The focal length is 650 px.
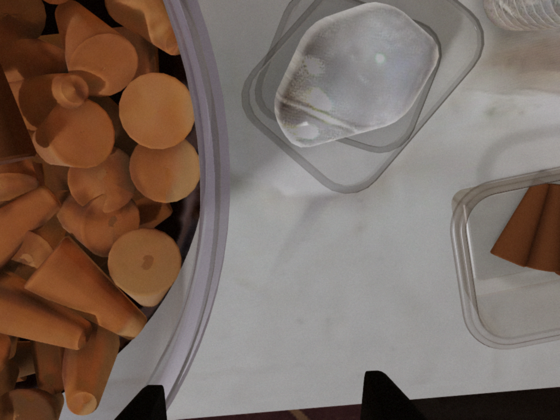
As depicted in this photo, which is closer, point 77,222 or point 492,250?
point 77,222

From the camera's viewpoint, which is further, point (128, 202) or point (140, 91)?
point (128, 202)

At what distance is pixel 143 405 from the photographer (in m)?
0.099

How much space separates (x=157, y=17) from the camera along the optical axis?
6.38 inches

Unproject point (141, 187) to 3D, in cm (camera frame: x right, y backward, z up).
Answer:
(-3.4, -15.9, 0.6)

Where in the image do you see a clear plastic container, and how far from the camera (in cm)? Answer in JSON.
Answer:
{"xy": [410, 59], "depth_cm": 25.3}

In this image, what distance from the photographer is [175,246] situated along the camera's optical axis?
158mm

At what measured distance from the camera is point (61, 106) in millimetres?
155

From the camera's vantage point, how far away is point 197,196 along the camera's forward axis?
193mm

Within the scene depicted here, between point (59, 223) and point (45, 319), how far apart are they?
27 mm

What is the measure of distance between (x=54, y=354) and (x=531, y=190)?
0.722ft

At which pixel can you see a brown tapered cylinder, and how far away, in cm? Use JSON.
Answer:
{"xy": [512, 235], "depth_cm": 29.8}

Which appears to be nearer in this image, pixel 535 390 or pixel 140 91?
pixel 140 91

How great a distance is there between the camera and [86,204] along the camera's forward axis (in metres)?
0.163

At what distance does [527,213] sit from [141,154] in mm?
204

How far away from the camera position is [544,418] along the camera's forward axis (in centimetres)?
95.3

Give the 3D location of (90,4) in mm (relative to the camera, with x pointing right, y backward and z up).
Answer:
(-55, -190, 60)

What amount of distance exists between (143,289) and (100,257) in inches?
1.38

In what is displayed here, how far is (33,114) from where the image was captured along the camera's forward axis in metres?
0.162
